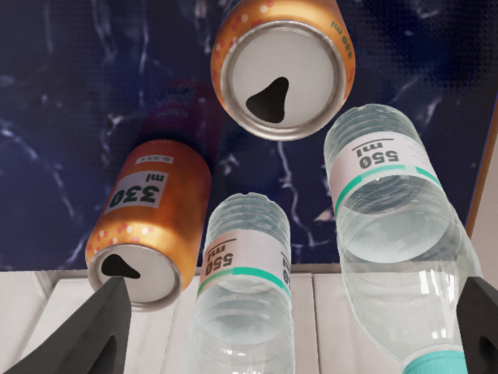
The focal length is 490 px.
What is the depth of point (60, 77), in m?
0.335
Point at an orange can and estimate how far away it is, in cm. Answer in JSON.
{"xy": [276, 25], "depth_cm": 20.4}
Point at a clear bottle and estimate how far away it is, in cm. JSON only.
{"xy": [227, 346], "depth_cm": 26.2}
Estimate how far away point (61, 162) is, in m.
0.376
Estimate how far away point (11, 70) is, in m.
0.333
